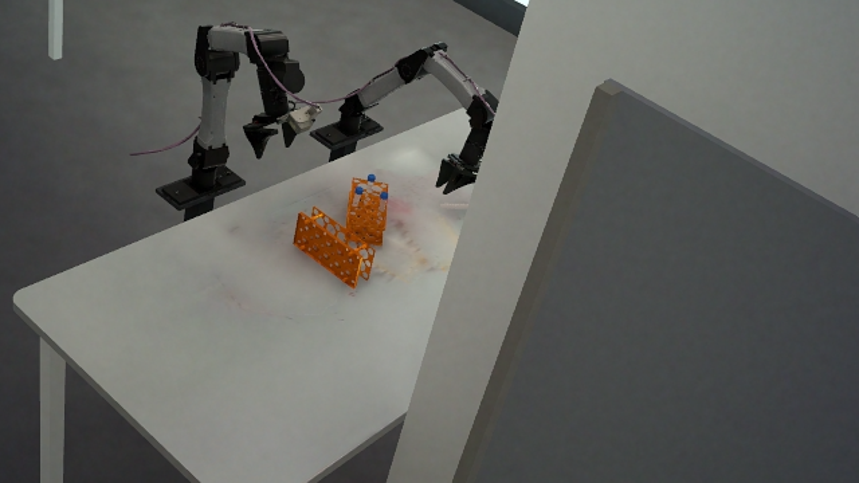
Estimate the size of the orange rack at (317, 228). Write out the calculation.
Physical span ≈ 22.7 cm
Opposite edges: (298, 220), (369, 273)
Apparent span = sqrt((369 - 298)^2 + (273 - 220)^2) = 89 px
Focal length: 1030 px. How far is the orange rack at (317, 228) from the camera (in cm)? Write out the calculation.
Distance from the camera = focal length * physical span / apparent span = 1030 * 22.7 / 89 = 262.7 cm
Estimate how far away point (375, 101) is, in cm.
299.0
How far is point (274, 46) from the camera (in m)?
2.304
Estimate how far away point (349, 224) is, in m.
2.703
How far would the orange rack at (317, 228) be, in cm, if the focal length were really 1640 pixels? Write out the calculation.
Distance from the camera = focal length * physical span / apparent span = 1640 * 22.7 / 89 = 418.3 cm
